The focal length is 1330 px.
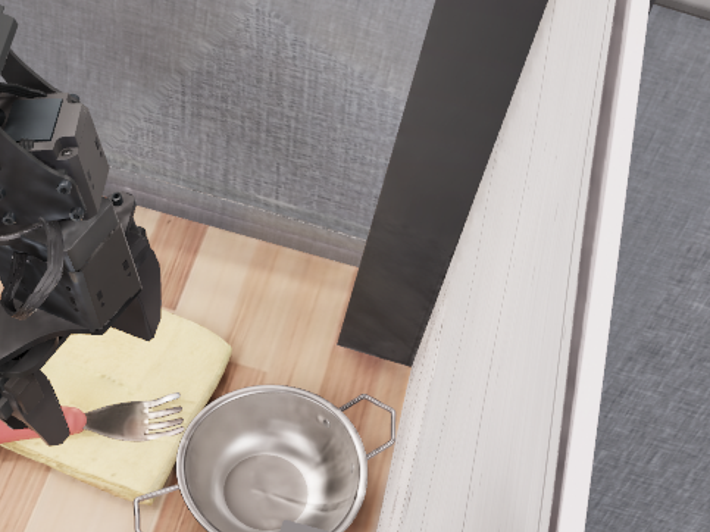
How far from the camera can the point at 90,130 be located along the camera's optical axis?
473 millimetres

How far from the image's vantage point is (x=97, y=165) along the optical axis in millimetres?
480

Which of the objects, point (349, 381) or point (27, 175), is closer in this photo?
point (27, 175)

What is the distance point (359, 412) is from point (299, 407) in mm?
45

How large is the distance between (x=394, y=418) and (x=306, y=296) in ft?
0.367

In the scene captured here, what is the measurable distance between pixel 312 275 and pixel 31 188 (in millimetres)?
356

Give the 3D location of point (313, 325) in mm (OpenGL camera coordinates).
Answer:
(-24, -35, -783)

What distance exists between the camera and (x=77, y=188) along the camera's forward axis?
0.461 meters

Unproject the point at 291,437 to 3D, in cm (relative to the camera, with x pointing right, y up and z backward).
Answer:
(-3.4, -9.3, -72.8)

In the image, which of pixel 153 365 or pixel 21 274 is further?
pixel 153 365

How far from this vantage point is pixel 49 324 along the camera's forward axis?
508 mm

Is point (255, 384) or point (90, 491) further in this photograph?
point (255, 384)

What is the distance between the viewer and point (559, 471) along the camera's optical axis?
27.7 centimetres

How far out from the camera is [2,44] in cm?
44.0

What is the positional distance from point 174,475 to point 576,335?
0.444 m

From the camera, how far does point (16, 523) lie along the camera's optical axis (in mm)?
680

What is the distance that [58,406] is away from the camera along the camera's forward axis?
0.537 metres
